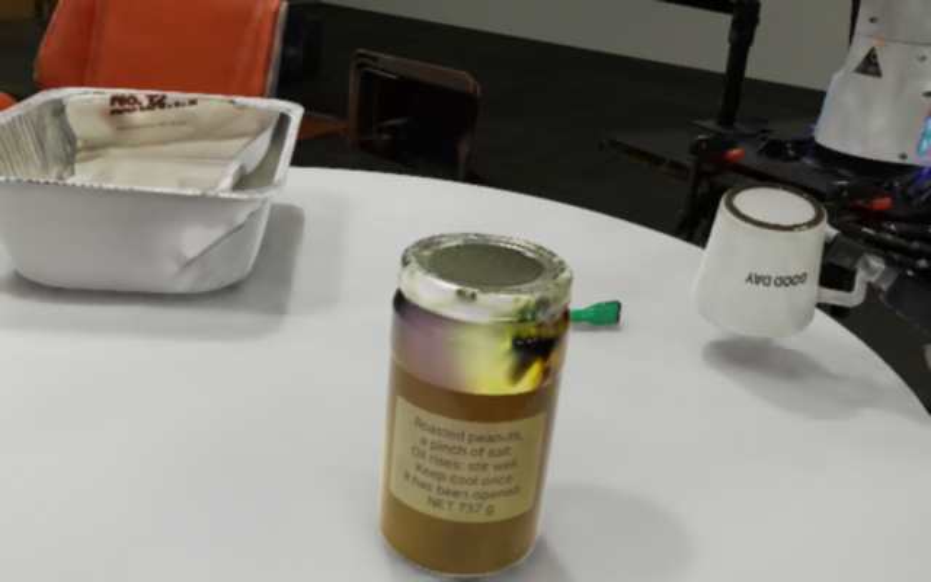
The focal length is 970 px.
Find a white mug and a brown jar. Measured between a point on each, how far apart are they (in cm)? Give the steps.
White mug: pixel (732, 285), depth ≈ 71.9 cm
Brown jar: pixel (461, 502), depth ≈ 47.0 cm
Difference in the image plane ≈ 22.6 cm
Depth difference = 71.9 - 47.0 = 24.9 cm
Distance = sqrt(difference in the image plane^2 + depth difference^2) = sqrt(22.6^2 + 24.9^2) = 33.6 cm
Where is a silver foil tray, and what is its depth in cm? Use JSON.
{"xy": [214, 242], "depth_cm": 75.3}
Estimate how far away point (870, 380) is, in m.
0.757
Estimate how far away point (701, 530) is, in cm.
55.0
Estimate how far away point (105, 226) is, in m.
0.731
